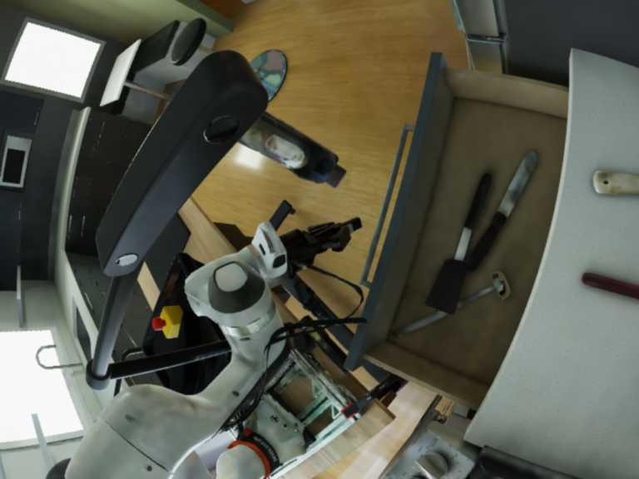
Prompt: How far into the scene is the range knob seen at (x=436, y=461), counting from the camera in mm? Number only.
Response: 375

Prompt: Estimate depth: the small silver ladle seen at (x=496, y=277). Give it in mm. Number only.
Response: 499

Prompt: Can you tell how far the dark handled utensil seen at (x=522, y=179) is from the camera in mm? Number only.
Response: 511

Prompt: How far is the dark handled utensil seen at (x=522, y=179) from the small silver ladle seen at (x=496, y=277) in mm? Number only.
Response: 209

